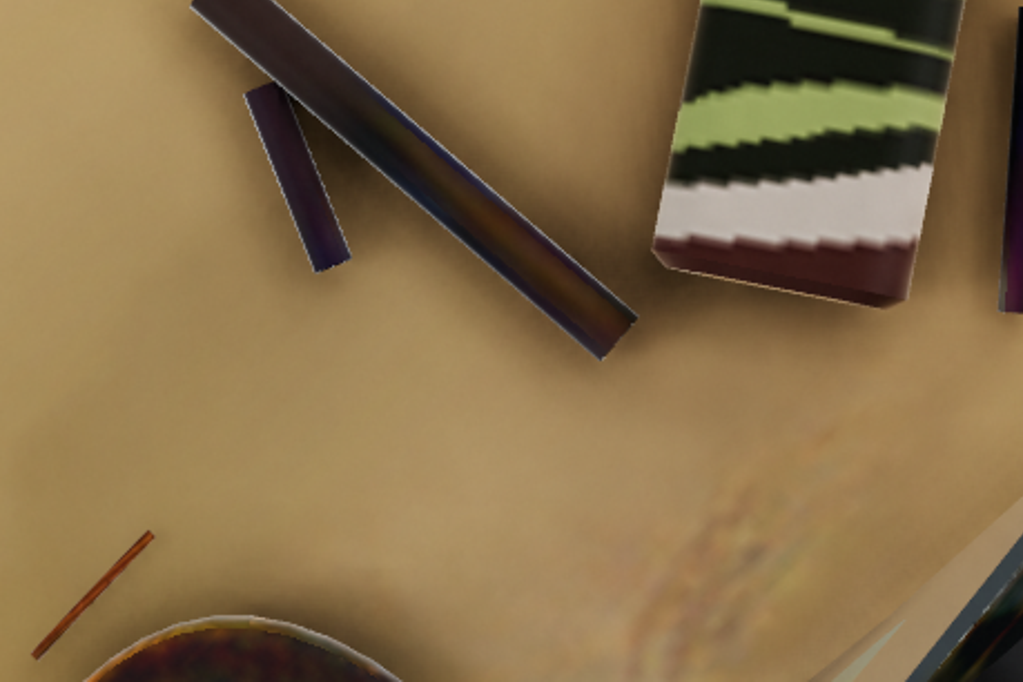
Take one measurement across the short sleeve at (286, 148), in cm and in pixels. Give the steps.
Real span ≈ 1.7 cm
Endpoints: (261, 84), (334, 266)
Apparent span = √((334 − 261)² + (266 − 84)²) = 196 px
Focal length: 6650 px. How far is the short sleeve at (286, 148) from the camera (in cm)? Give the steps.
Distance from the camera = focal length × real span ÷ apparent span = 6650 × 1.7 ÷ 196 = 57.7 cm
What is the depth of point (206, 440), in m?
0.593
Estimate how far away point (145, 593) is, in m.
0.592
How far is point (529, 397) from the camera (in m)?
0.593
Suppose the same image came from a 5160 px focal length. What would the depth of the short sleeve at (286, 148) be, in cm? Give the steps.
Distance from the camera = focal length × real span ÷ apparent span = 5160 × 1.7 ÷ 196 = 44.8 cm
